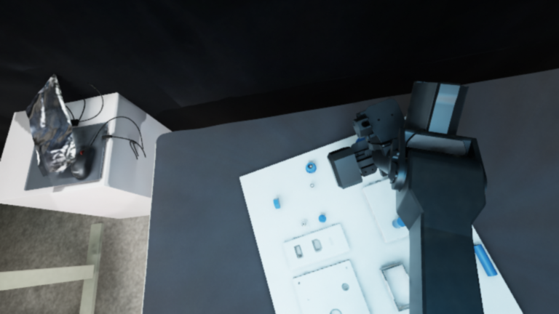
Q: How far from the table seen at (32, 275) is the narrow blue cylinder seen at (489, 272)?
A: About 65.4 inches.
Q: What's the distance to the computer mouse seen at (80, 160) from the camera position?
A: About 36.1 inches.
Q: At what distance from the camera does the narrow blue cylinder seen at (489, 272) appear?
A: About 17.0 inches.
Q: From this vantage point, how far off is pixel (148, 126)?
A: About 47.4 inches.
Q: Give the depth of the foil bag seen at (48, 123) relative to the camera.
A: About 36.2 inches.
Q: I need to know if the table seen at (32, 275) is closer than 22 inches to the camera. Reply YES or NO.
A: NO.
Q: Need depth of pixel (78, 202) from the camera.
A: About 43.7 inches.
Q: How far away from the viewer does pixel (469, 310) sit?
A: About 7.1 inches.
